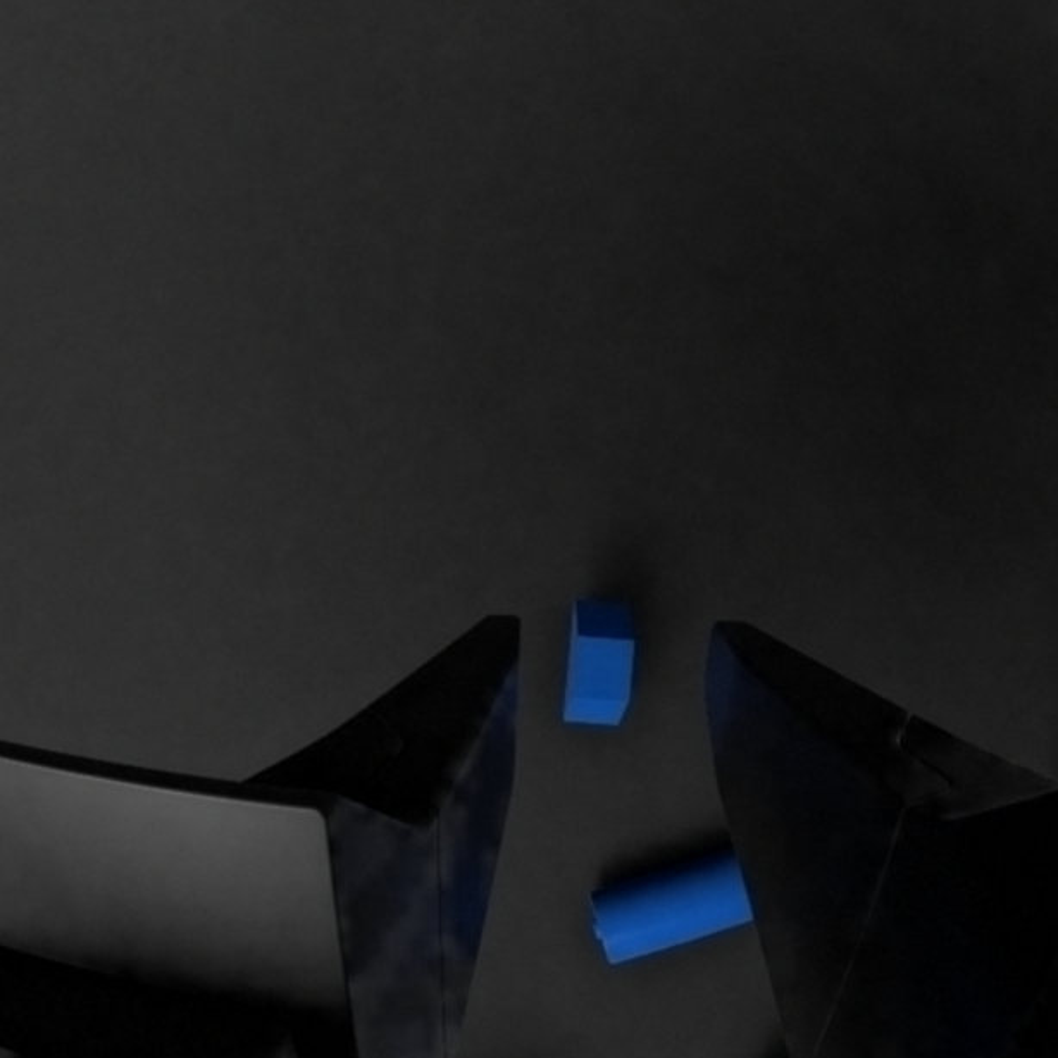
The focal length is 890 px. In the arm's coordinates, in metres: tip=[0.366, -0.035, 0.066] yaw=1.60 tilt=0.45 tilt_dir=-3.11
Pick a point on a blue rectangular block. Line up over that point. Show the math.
Blue rectangular block: at (595, 660)
Spot straight below the gripper: (598, 648)
Offset right in the image ≈ 0.000 m
Offset up in the image ≈ -0.002 m
Image right, in the arm's axes = (cos(yaw), sin(yaw)) = (cos(1.60), sin(1.60)) = (-0.029, 1.000)
Image up, in the arm's axes = (-sin(yaw), cos(yaw)) = (-1.000, -0.029)
Move = offset right · image right + offset up · image up = 0.000 · (-0.029, 1.000) + (-0.002) · (-1.000, -0.029) = (0.002, 0.000) m
Target = tip + move = (0.366, -0.035) + (0.002, 0.000) = (0.368, -0.035) m
Length of the move = √(0.002² + 0.000²) = 0.002 m
Lined up before the move (within 0.02 m)? 0.002 < 0.02, so yes
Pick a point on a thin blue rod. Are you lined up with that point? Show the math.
Thin blue rod: at (726, 903)
Spot straight below the gripper: (598, 648)
Offset right in the image ≈ 0.026 m
Offset up in the image ≈ -0.047 m
Image right, in the arm's axes = (cos(yaw), sin(yaw)) = (cos(1.60), sin(1.60)) = (-0.029, 1.000)
Image up, in the arm's axes = (-sin(yaw), cos(yaw)) = (-1.000, -0.029)
Move = offset right · image right + offset up · image up = 0.026 · (-0.029, 1.000) + (-0.047) · (-1.000, -0.029) = (0.046, 0.027) m
Target = tip + move = (0.366, -0.035) + (0.046, 0.027) = (0.412, -0.008) m
Length of the move = √(0.046² + 0.027²) = 0.053 m
Lined up (within 0.02 m)? 0.053 ≥ 0.02, so no
